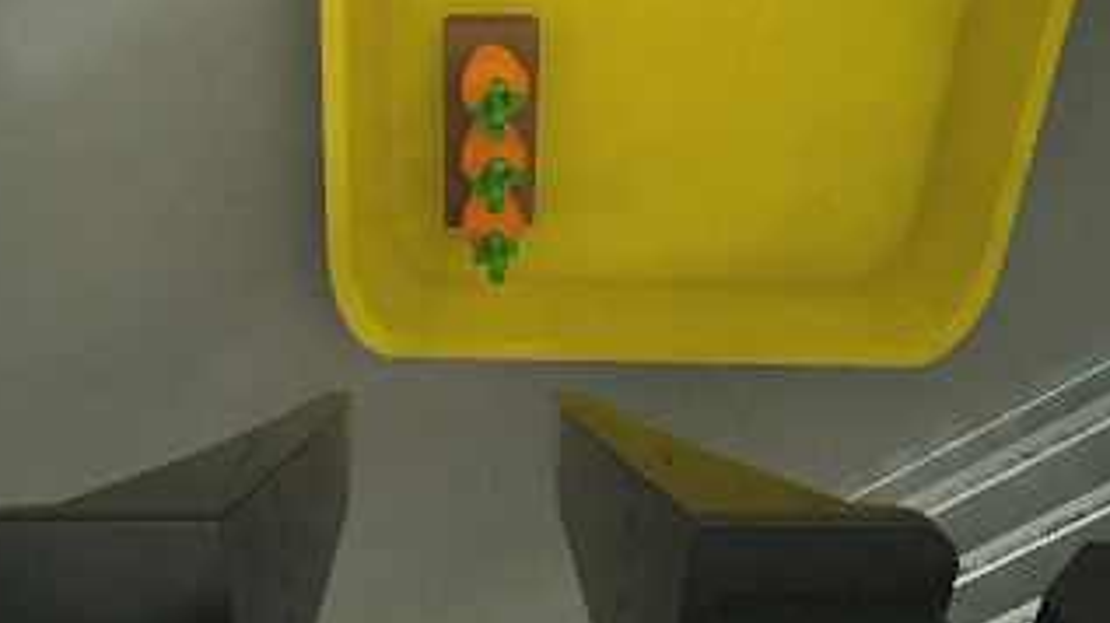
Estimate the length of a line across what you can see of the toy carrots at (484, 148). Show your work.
True size ≈ 2.1 cm
Edge pixels: (445, 148), (535, 148)
Apparent size = 535 − 445 = 90 px
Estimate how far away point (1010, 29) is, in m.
0.252
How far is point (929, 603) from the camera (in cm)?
11.9
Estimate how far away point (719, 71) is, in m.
0.270
